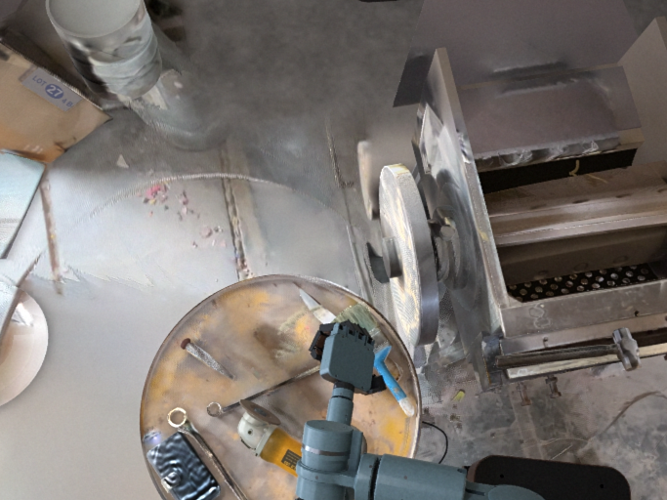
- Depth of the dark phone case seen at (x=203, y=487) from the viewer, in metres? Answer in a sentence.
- In camera coordinates, the dark phone case seen at (x=203, y=487) has a depth of 1.50 metres.
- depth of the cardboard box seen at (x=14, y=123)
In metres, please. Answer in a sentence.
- The z-distance from the camera to the cardboard box seen at (x=14, y=123) is 2.86 metres.
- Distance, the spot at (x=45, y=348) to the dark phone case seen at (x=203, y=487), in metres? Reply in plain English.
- Straight-line distance, the spot at (x=45, y=348) to the dark phone case seen at (x=203, y=487): 1.28 metres.
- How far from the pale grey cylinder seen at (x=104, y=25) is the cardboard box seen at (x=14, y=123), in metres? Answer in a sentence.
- The straight-line distance between the cardboard box seen at (x=14, y=123) and the pale grey cylinder seen at (x=104, y=25) is 0.61 metres.
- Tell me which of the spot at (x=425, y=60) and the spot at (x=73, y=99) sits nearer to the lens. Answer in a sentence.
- Between the spot at (x=425, y=60) and the spot at (x=73, y=99), the one that comes first in depth is the spot at (x=425, y=60).
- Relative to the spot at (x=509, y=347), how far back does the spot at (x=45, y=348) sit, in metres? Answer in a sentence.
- The difference in camera distance, the spot at (x=45, y=348) minus the spot at (x=509, y=347), is 0.82 metres.
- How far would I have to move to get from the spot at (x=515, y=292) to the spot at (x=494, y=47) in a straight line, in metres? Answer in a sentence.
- As the crow flies, the spot at (x=515, y=292) to the spot at (x=494, y=47) is 0.71 metres.
